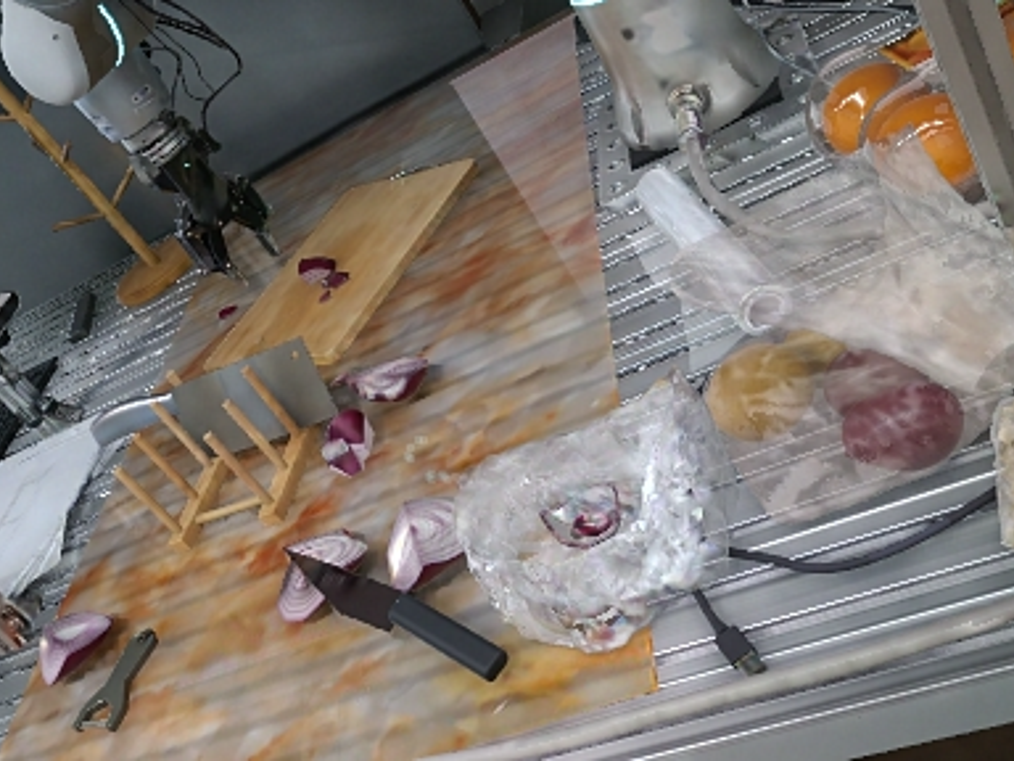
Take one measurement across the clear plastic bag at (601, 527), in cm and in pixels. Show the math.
True span ~ 17.5 cm
Edge pixels: (481, 586), (731, 465)
Apparent span = sqrt((731 - 481)**2 + (586 - 465)**2) = 278 px
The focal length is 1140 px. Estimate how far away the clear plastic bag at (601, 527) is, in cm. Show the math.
Distance from the camera = focal length * true span / apparent span = 1140 * 17.5 / 278 = 71.8 cm
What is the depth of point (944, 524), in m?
0.615
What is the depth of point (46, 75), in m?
1.151
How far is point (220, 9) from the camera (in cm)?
166.2
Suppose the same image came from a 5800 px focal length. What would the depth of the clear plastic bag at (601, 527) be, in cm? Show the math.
Distance from the camera = focal length * true span / apparent span = 5800 * 17.5 / 278 = 365.1 cm
